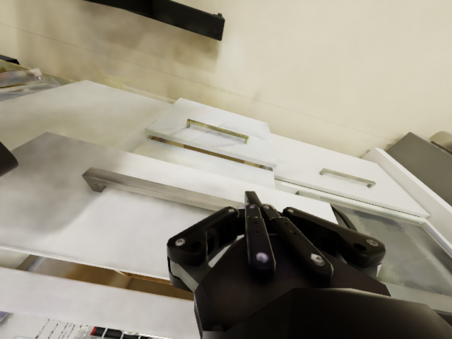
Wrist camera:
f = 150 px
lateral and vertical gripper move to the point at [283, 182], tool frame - right 0.190 m and down 0.102 m
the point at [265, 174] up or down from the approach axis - down
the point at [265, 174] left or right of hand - right
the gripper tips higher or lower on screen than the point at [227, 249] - higher
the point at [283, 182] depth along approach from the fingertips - 0.355 m
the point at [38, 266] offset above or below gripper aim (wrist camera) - down 0.139 m
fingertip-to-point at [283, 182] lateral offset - right 0.190 m
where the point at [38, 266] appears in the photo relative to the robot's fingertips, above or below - below
